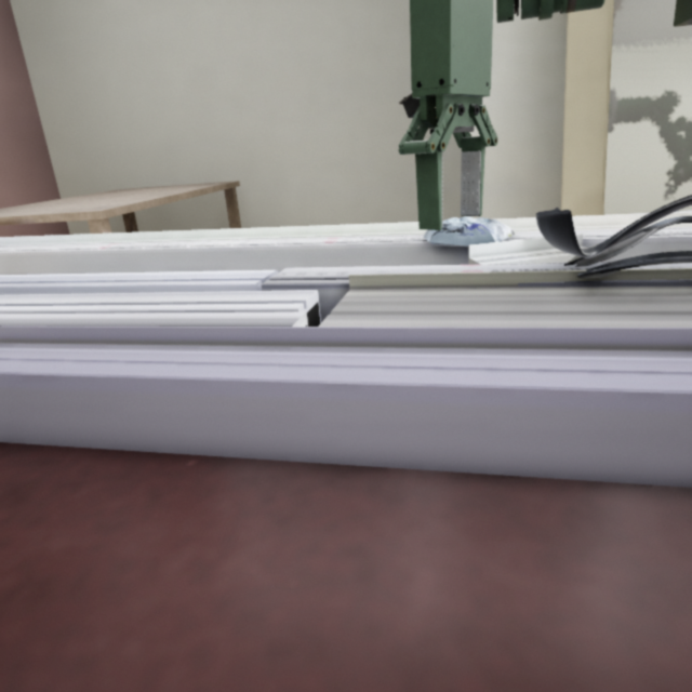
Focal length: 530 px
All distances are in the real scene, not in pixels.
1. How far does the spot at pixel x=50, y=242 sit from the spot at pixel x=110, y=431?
64.8cm.
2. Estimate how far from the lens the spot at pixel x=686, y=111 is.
166.9cm.
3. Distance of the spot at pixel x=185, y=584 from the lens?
21.1cm.
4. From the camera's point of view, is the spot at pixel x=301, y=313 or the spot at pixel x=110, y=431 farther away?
The spot at pixel x=301, y=313.
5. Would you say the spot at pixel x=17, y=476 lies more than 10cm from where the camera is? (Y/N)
Y.
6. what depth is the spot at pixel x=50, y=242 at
83.0cm.
